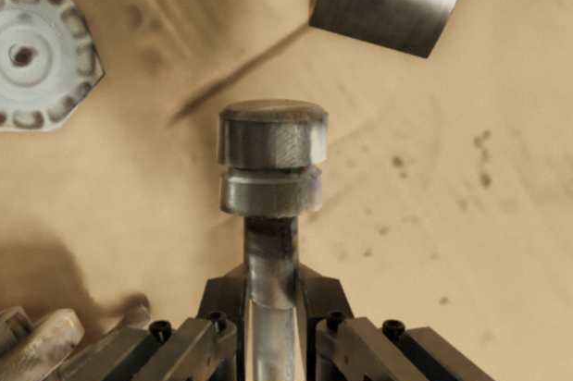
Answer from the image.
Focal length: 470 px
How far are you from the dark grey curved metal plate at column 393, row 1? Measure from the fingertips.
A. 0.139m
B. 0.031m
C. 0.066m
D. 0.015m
A. 0.139m
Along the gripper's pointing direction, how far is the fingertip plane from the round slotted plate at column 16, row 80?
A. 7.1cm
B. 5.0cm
A. 7.1cm
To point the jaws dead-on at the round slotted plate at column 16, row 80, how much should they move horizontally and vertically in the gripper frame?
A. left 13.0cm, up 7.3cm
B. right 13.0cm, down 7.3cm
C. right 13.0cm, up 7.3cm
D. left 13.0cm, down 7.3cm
A. left 13.0cm, up 7.3cm
